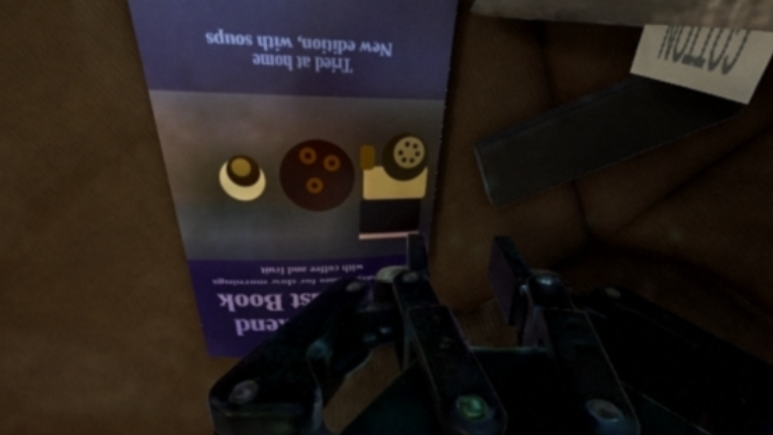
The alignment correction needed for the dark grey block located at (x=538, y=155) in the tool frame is 5.6 cm to the right and 2.9 cm up.
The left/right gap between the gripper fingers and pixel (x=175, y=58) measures 13.3 cm to the left.
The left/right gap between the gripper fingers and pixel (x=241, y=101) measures 10.6 cm to the left.
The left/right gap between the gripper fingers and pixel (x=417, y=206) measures 1.3 cm to the left.
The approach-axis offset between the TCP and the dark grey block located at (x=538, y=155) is 7.1 cm.
